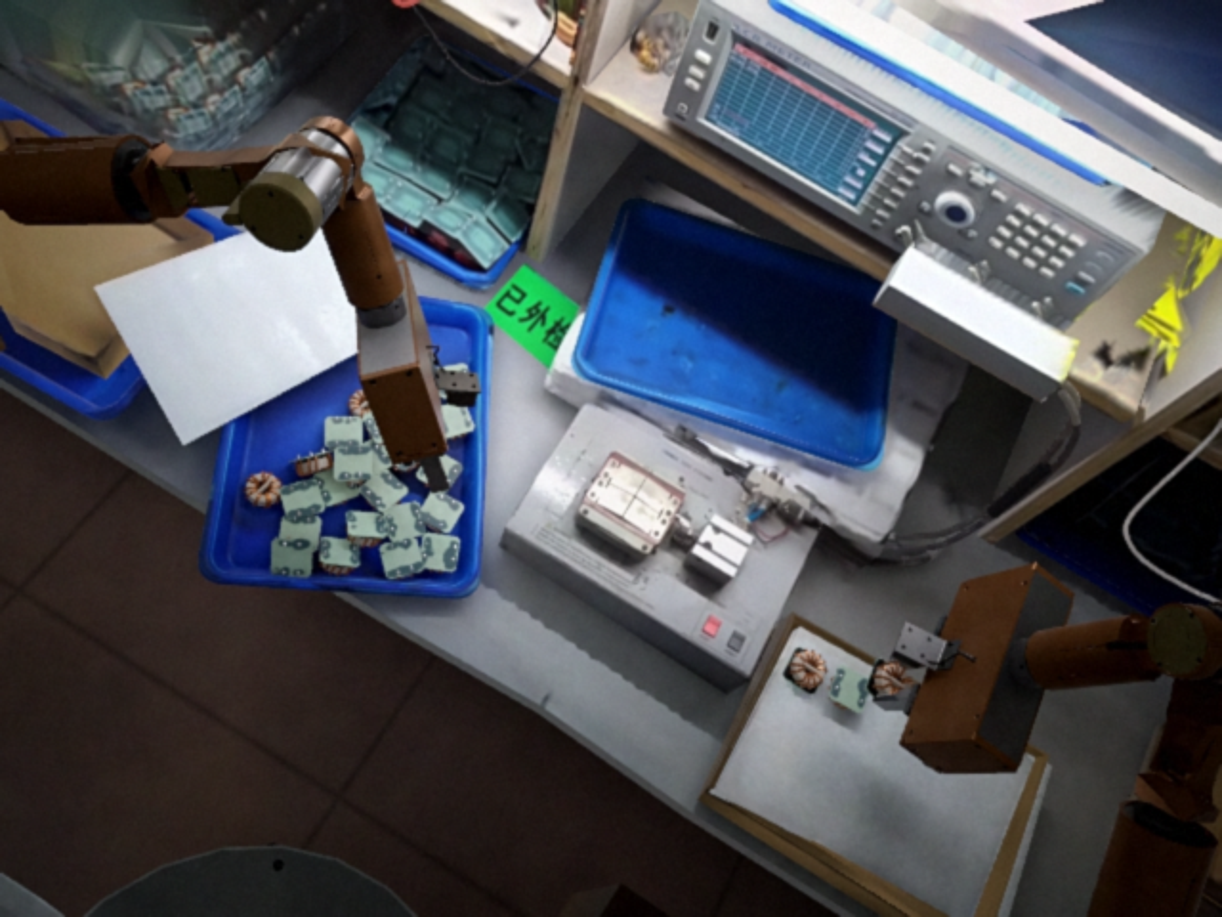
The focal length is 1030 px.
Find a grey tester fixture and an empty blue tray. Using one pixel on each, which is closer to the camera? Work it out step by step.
Grey tester fixture: pixel (631, 537), depth ~ 97.4 cm
Empty blue tray: pixel (694, 312), depth ~ 113.0 cm
Comparison: 97.4 < 113.0
Closer to the camera: grey tester fixture
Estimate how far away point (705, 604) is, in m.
0.98
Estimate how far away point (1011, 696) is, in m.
0.75
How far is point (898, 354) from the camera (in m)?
1.18
